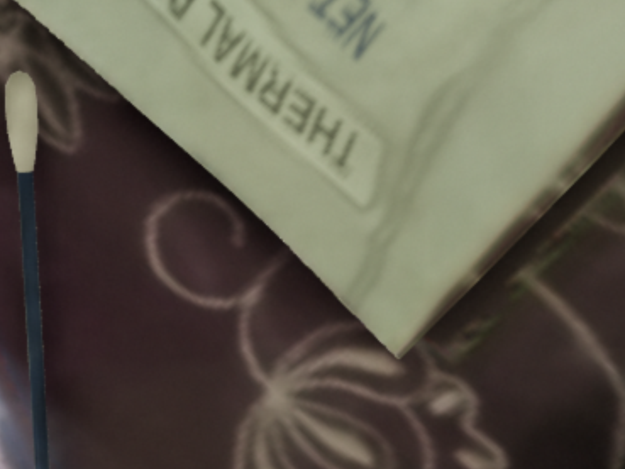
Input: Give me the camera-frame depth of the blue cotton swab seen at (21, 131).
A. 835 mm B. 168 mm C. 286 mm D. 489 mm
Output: B
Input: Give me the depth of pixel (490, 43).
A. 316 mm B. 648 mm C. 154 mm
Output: C
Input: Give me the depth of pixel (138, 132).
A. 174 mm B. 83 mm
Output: A
